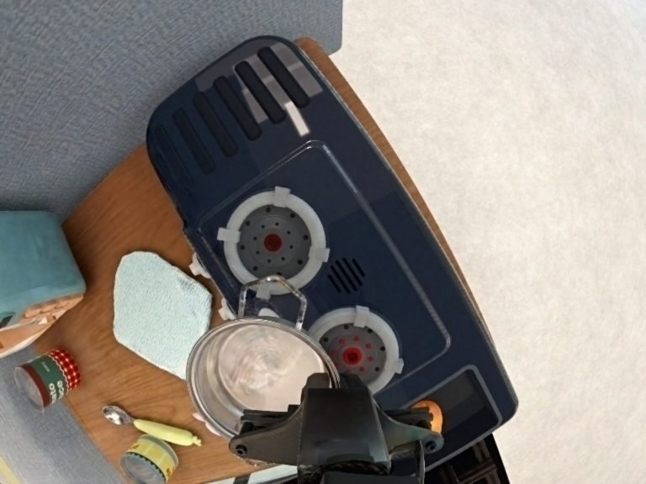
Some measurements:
Estimate depth: the tomato sauce can at 40,391.
(A) 1055 millimetres
(B) 225 millimetres
(C) 2287 millimetres
(D) 487 millimetres
Answer:
B
Estimate depth: the spoon at 123,418.
(A) 2378 millimetres
(B) 303 millimetres
(C) 602 millimetres
(D) 1196 millimetres
Answer:
B
Estimate depth: the light blue cloth at 141,293.
(A) 598 millimetres
(B) 283 millimetres
Answer:
B
Estimate depth: the surface at 321,34.
(A) 203 millimetres
(B) 762 millimetres
(C) 490 millimetres
(D) 316 millimetres
Answer:
D
Estimate depth: the surface at 360,128.
(A) 113 millimetres
(B) 230 millimetres
(C) 467 millimetres
Answer:
B
Estimate depth: the surface at 119,389.
(A) 710 millimetres
(B) 301 millimetres
(C) 463 millimetres
Answer:
B
Not the pixel distance, the real one: how far is the spoon at 123,418 from the light blue cloth at 141,293?
(A) 95 millimetres
(B) 292 millimetres
(C) 201 millimetres
(D) 138 millimetres
Answer:
C
depth of the surface at 419,217
(A) 232 millimetres
(B) 427 millimetres
Answer:
A
